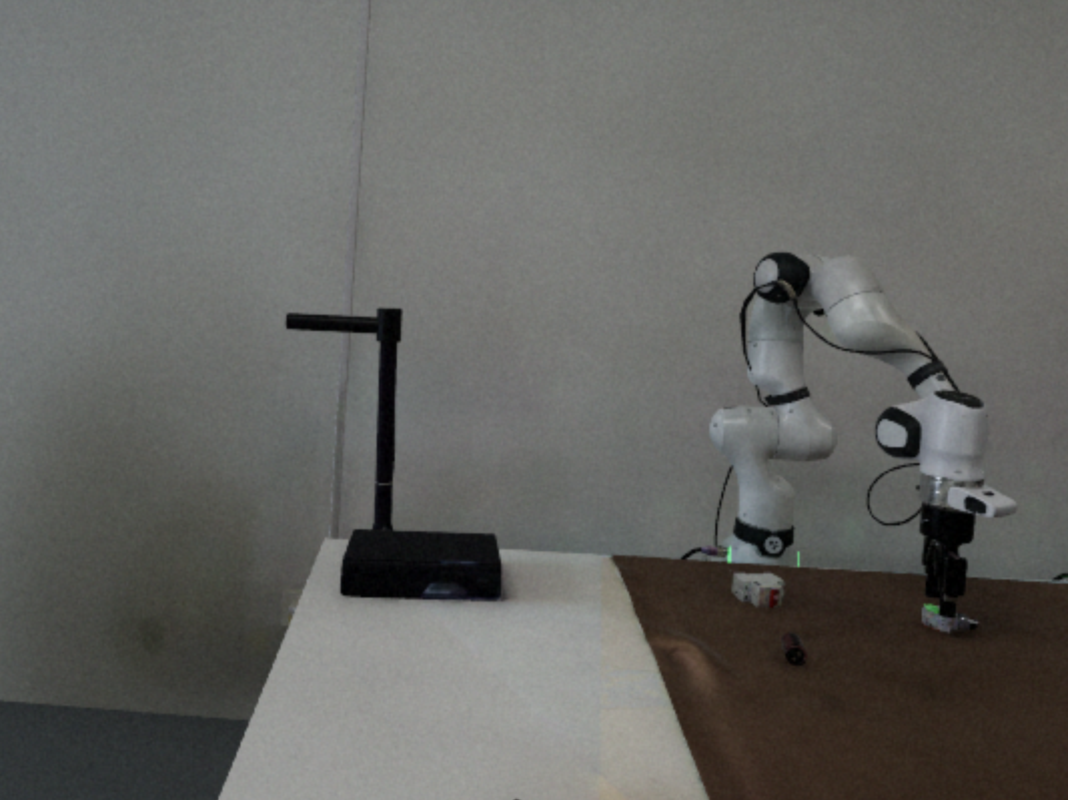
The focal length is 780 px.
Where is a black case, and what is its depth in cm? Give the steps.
Pixel: (391, 560)
Edges: (342, 562), (500, 568)
Apparent span = √((500 - 342)² + (568 - 562)²) = 158 px
Physical span ≈ 26.5 cm
Distance = focal length × physical span / apparent span = 780 × 26.5 / 158 = 130.8 cm
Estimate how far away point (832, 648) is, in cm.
118.1
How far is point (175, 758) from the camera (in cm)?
204.9
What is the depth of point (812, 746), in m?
0.918
